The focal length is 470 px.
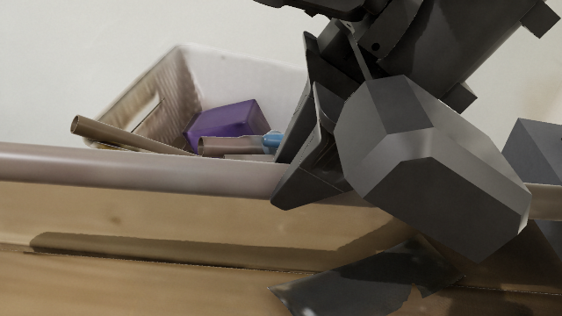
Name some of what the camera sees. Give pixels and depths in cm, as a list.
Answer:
- dark flat strip (321, 297): 30.4 cm

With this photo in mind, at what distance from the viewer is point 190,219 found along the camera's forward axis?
0.36 metres

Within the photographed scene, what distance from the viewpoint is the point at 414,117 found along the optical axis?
0.438ft

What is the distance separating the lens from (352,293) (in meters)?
0.31

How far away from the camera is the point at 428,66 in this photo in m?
0.18

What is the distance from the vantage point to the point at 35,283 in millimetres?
290

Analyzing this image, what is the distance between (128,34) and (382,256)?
688mm

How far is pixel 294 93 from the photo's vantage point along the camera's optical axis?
0.73m

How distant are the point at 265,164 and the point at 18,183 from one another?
22.9 cm

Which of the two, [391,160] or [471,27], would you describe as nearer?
[391,160]

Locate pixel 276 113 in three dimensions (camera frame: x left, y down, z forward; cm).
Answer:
(0.8, -7.2, 76.1)

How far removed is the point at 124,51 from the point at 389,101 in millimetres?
821

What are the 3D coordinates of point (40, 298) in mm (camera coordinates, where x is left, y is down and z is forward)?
(144, 85, 281)

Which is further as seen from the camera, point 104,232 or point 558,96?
point 558,96

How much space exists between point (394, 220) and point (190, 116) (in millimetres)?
495

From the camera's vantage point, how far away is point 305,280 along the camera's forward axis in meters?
0.32

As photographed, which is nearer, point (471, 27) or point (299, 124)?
point (471, 27)

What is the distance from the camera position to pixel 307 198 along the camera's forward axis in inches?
9.22
